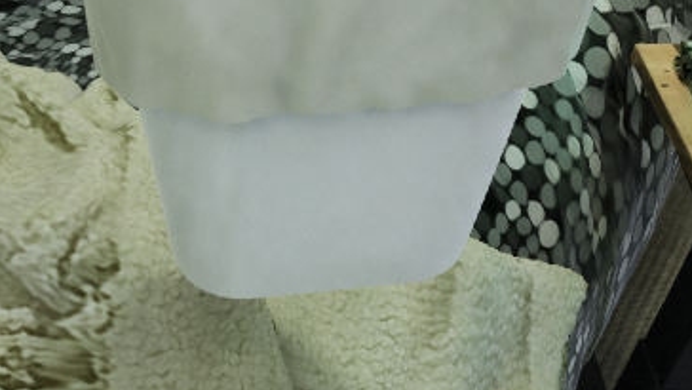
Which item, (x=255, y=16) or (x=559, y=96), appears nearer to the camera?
(x=255, y=16)

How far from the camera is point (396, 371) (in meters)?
0.794

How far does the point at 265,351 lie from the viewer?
0.691 metres

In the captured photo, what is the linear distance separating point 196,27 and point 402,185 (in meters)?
0.181

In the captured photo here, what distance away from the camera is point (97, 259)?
670 millimetres

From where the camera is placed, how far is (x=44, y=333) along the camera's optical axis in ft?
2.183

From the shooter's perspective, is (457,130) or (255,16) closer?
(255,16)

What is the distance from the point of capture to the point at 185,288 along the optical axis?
69.2 cm

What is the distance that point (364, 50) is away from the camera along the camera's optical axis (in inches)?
16.22

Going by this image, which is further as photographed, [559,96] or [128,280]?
[559,96]

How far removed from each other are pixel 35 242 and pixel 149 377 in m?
0.150

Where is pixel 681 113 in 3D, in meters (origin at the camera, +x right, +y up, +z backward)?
(0.395, 0.098, -1.048)

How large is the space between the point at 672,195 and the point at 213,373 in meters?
1.601

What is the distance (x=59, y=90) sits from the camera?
850mm

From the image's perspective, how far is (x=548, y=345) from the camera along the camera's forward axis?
0.896 meters

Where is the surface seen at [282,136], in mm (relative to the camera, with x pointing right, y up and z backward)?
(-35, 32, -464)

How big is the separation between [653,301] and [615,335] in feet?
0.427
